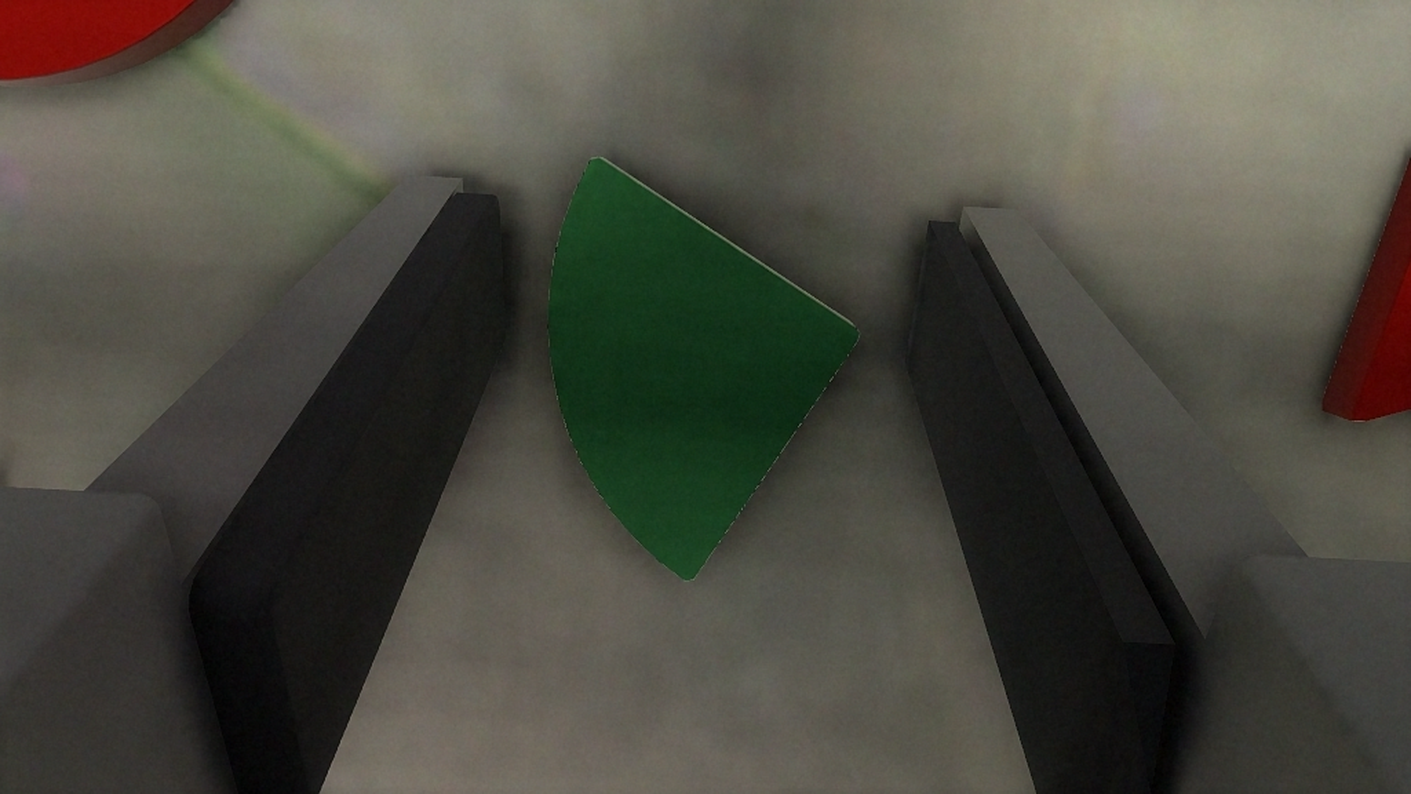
**Does a 1 cm opening suffice to grasp the dark green quarter circle seen at x=674, y=314 across its width?**
No.

**I want to know how far the dark green quarter circle seen at x=674, y=314 is from the camera.**
The depth is 7.9 cm.

